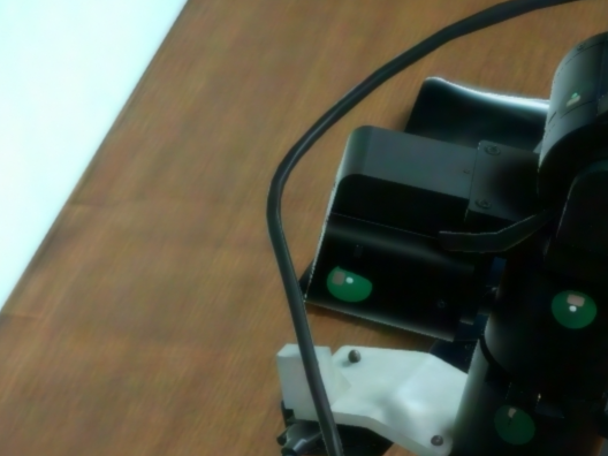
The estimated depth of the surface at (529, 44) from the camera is 2.25m.
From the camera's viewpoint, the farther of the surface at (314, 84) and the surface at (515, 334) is the surface at (314, 84).
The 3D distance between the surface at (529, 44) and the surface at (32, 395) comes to 0.38m.
